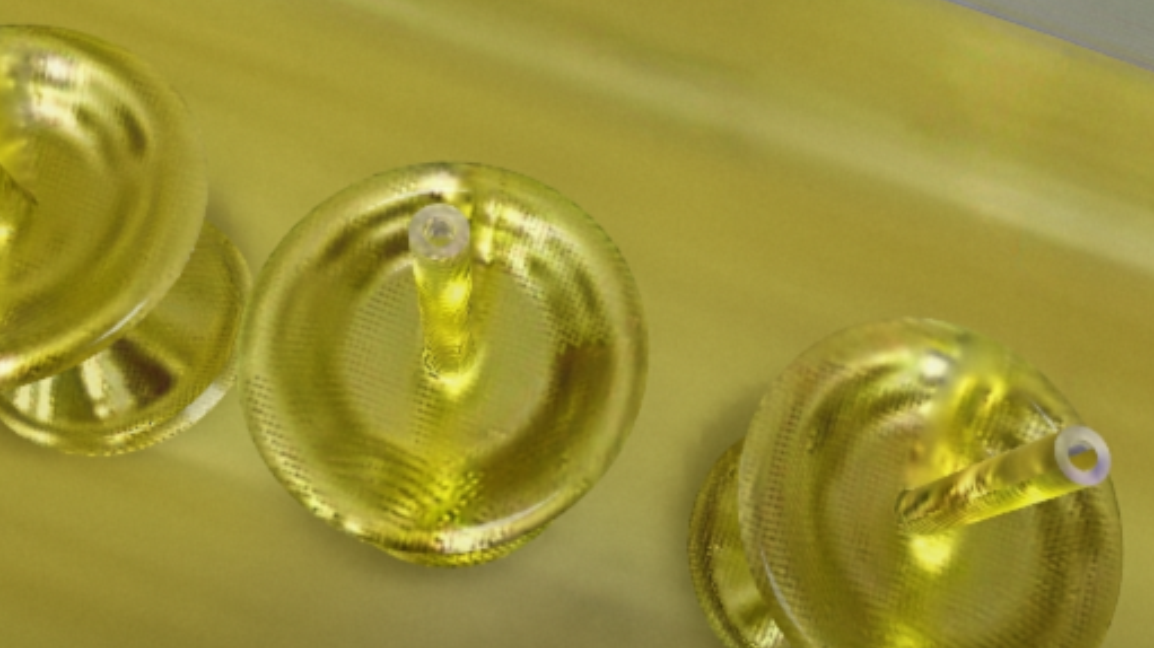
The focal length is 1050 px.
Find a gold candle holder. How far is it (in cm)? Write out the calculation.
Position in the image: (430, 333)
Opposite edges: (298, 502), (586, 213)
Size in pixels = √((586 − 298)² + (502 − 213)²) = 408 px
Physical size ≈ 7.2 cm
Distance = focal length × physical size / size in pixels = 1050 × 7.2 / 408 = 18.5 cm
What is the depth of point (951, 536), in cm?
19.6
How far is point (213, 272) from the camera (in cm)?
25.6
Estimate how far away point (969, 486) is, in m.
0.17
